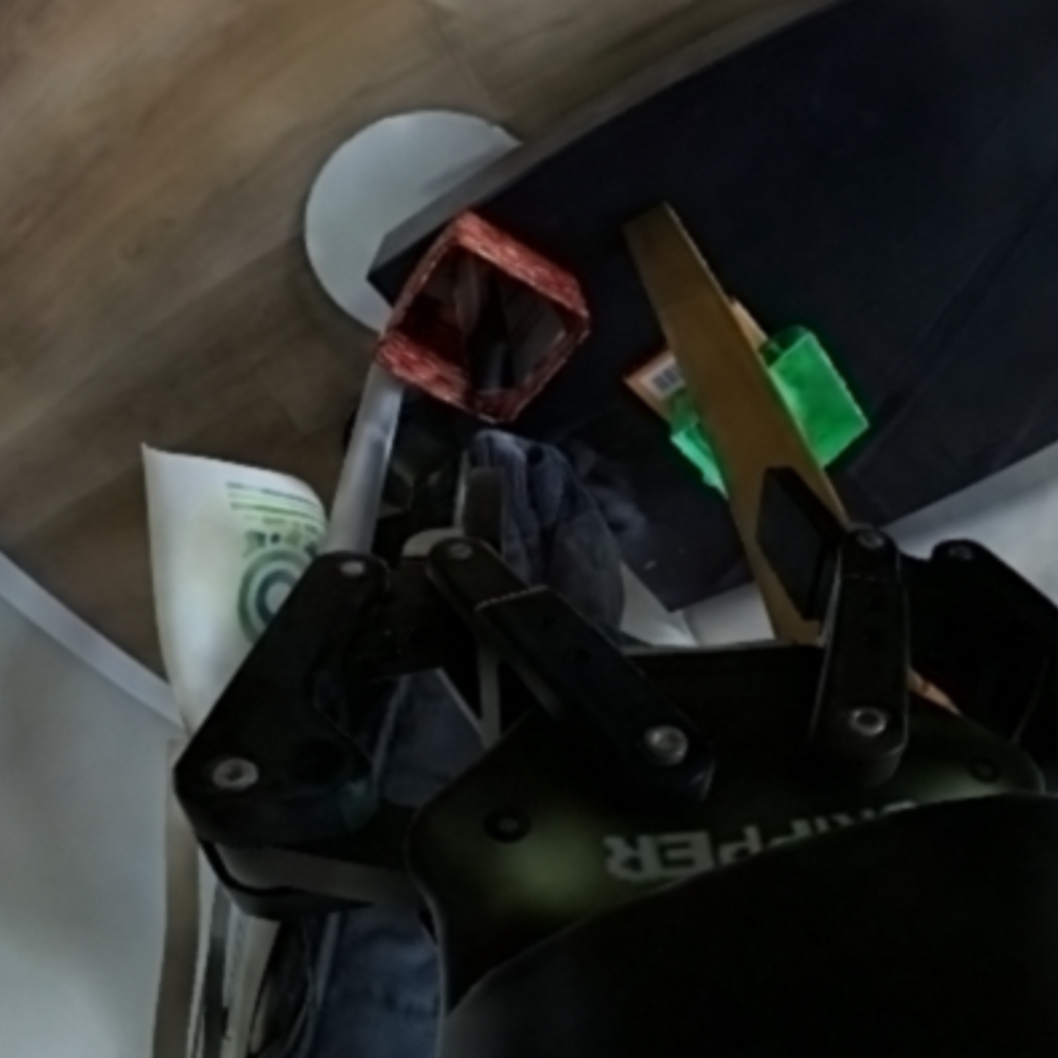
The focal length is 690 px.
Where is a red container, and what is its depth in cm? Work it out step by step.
Position in the image: (412, 310)
Opposite edges: (440, 399), (532, 250)
Span in pixels = √((532 - 440)² + (399 - 250)²) = 175 px
Real span ≈ 14.3 cm
Depth = focal length · real span / span in pixels = 690 · 14.3 / 175 = 56.4 cm
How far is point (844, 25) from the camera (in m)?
0.414
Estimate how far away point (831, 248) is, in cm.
54.2
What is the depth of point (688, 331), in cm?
39.1
